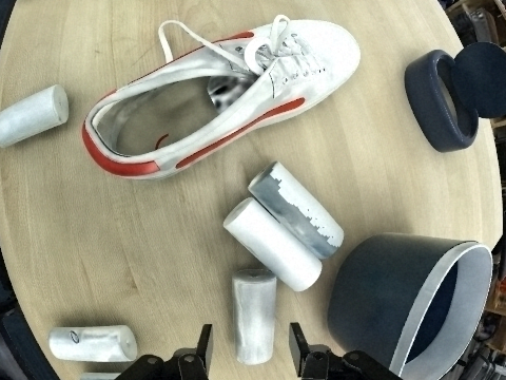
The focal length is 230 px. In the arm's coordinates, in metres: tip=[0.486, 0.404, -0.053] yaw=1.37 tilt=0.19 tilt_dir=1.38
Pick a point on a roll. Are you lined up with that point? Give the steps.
Roll: at (251, 352)
Spot straight below the gripper: (249, 327)
Error right in the picture ~ 0.001 m
Error up in the picture ~ -0.025 m
Picture right, in the arm's axes = (cos(yaw), sin(yaw)) = (cos(1.37), sin(1.37)) = (0.199, 0.980)
Picture up, in the arm's axes = (-sin(yaw), cos(yaw)) = (-0.980, 0.199)
Move = error right * picture right + error up * picture up = 0.001 * (0.199, 0.980) + (-0.025) * (-0.980, 0.199) = (0.025, -0.004) m
Goal = tip + move = (0.486, 0.404) + (0.025, -0.004) = (0.511, 0.400) m
Length of the move = sqrt(0.025**2 + (-0.004)**2) = 0.025 m
Lined up (within 0.02 m)? 0.025 >= 0.02, so no
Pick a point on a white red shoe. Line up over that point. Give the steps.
White red shoe: at (146, 119)
Spot straight below the gripper: (249, 327)
Error right in the picture ~ -0.076 m
Error up in the picture ~ 0.152 m
Picture right, in the arm's axes = (cos(yaw), sin(yaw)) = (cos(1.37), sin(1.37)) = (0.199, 0.980)
Picture up, in the arm's axes = (-sin(yaw), cos(yaw)) = (-0.980, 0.199)
Move = error right * picture right + error up * picture up = -0.076 * (0.199, 0.980) + 0.152 * (-0.980, 0.199) = (-0.164, -0.044) m
Goal = tip + move = (0.486, 0.404) + (-0.164, -0.044) = (0.322, 0.360) m
Length of the move = sqrt((-0.164)**2 + (-0.044)**2) = 0.170 m
Lined up to begin with (within 0.02 m)? 0.170 >= 0.02, so no
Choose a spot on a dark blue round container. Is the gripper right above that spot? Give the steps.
Dark blue round container: at (436, 314)
Spot straight below the gripper: (249, 327)
Error right in the picture ~ 0.206 m
Error up in the picture ~ -0.041 m (measured in the arm's xy plane; from this camera angle, the point appears above the landing spot)
Picture right, in the arm's axes = (cos(yaw), sin(yaw)) = (cos(1.37), sin(1.37)) = (0.199, 0.980)
Picture up, in the arm's axes = (-sin(yaw), cos(yaw)) = (-0.980, 0.199)
Move = error right * picture right + error up * picture up = 0.206 * (0.199, 0.980) + (-0.041) * (-0.980, 0.199) = (0.081, 0.194) m
Goal = tip + move = (0.486, 0.404) + (0.081, 0.194) = (0.567, 0.598) m
Length of the move = sqrt(0.081**2 + 0.194**2) = 0.210 m
Lined up (within 0.02 m)? 0.210 >= 0.02, so no
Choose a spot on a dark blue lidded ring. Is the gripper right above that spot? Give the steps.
Dark blue lidded ring: at (467, 79)
Spot straight below the gripper: (249, 327)
Error right in the picture ~ 0.312 m
Error up in the picture ~ 0.248 m
Picture right, in the arm's axes = (cos(yaw), sin(yaw)) = (cos(1.37), sin(1.37)) = (0.199, 0.980)
Picture up, in the arm's axes = (-sin(yaw), cos(yaw)) = (-0.980, 0.199)
Move = error right * picture right + error up * picture up = 0.312 * (0.199, 0.980) + 0.248 * (-0.980, 0.199) = (-0.181, 0.355) m
Goal = tip + move = (0.486, 0.404) + (-0.181, 0.355) = (0.305, 0.759) m
Length of the move = sqrt((-0.181)**2 + 0.355**2) = 0.398 m
Lined up (within 0.02 m)? 0.398 >= 0.02, so no
